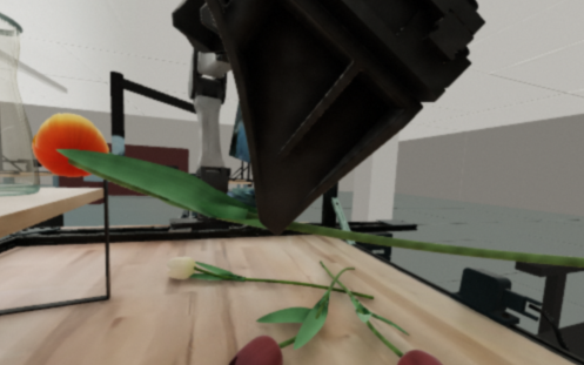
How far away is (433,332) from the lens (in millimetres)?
275

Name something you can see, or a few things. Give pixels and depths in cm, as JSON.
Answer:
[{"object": "orange yellow tulip flower", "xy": [58, 154], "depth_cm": 12.9}, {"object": "white tulip flower", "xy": [187, 269], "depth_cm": 37.1}, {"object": "dark red tulip flower", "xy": [259, 358], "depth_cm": 18.3}]

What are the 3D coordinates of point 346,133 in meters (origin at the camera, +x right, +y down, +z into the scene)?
(0.021, -0.019, 0.097)

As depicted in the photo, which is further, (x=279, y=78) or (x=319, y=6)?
(x=279, y=78)

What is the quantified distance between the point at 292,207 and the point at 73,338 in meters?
0.30

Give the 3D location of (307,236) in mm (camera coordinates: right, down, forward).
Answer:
(43, 159, 688)

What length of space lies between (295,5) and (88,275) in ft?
1.61

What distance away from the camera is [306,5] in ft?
0.23

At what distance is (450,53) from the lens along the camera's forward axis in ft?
0.21

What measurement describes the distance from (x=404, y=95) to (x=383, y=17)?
0.86 inches

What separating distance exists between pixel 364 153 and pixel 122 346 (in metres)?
0.29

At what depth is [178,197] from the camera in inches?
4.22

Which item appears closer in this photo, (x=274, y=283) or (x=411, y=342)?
(x=411, y=342)

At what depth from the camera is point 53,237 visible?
509mm

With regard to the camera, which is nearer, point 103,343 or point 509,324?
point 103,343

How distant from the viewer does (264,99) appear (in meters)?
0.10

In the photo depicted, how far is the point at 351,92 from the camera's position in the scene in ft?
0.30

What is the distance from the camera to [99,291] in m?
0.33
